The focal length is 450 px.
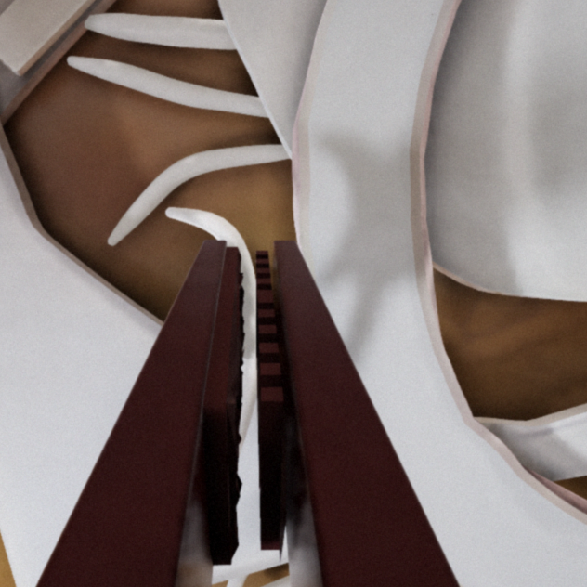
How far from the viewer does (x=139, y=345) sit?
3.97 inches

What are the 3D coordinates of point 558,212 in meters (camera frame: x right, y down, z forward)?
(0.066, -0.020, 0.115)

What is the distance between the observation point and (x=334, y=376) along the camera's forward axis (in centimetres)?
4.2

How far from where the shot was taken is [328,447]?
3.3 centimetres

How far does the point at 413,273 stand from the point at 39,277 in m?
0.083

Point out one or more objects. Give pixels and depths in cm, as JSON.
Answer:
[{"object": "white strip", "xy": [161, 30], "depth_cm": 11.1}]

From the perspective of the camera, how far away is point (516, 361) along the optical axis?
128 mm

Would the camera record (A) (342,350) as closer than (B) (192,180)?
Yes

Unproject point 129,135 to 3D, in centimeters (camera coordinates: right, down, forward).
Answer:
(-4.2, -4.0, 11.4)

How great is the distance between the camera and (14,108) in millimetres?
109

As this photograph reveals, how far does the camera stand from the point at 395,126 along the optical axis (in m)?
0.099

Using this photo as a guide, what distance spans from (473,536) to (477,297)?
0.197 feet

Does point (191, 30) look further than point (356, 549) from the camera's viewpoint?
Yes

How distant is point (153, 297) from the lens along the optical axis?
4.45 inches

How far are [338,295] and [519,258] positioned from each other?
0.049 metres

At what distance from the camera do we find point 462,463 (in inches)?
3.97
